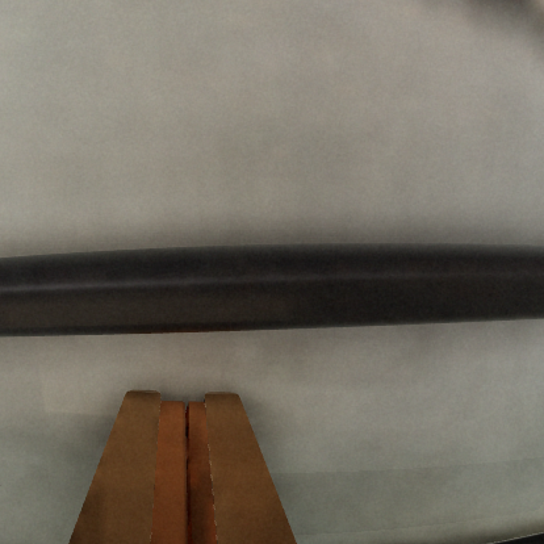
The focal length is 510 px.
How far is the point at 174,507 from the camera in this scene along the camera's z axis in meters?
0.04

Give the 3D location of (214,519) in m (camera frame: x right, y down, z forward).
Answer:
(-0.004, 0.021, 0.040)

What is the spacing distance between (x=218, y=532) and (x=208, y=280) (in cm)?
2.3

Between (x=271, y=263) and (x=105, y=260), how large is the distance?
0.02 meters

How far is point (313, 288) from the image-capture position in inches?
1.93

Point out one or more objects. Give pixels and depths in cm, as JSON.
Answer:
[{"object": "black chopstick", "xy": [367, 280], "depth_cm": 5.0}]

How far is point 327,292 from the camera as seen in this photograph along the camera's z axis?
0.05 metres

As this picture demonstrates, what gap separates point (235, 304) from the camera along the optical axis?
1.91 inches

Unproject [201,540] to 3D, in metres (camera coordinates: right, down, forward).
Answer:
(-0.005, 0.022, 0.037)

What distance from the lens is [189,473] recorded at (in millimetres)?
48

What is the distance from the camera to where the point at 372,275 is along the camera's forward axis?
5.0 cm

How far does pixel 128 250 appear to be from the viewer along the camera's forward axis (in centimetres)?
5.0

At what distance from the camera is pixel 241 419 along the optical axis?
0.184 feet
